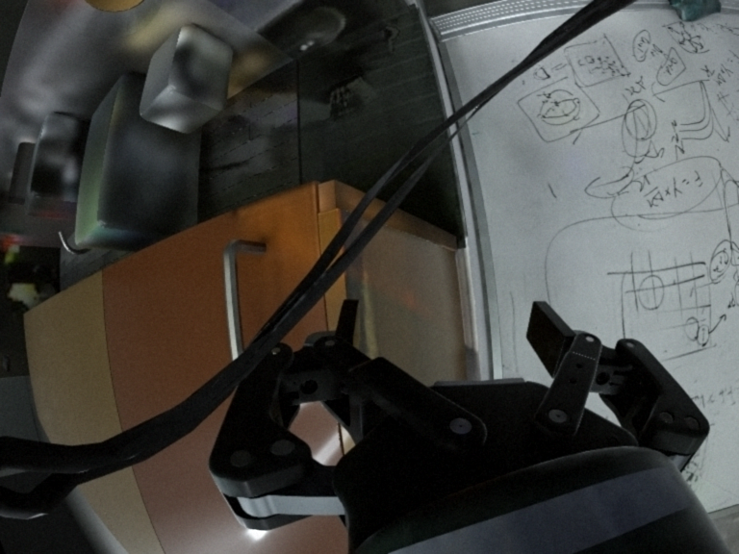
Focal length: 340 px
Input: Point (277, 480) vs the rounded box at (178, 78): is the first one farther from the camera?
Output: No
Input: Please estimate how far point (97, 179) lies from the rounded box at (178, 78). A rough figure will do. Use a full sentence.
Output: The estimated distance from the rounded box at (178, 78) to point (97, 179) is 11 in.
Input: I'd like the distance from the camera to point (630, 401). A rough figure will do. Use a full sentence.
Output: Point (630, 401) is at a depth of 4 in.
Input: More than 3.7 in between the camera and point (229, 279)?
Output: Yes
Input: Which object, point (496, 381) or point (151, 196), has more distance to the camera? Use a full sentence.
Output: Between point (151, 196) and point (496, 381), the one that lies farther from the camera is point (151, 196).
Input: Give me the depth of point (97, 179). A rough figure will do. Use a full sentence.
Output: Point (97, 179) is at a depth of 21 in.
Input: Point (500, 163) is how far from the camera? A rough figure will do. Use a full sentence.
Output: The distance from the camera to point (500, 163) is 24 in.
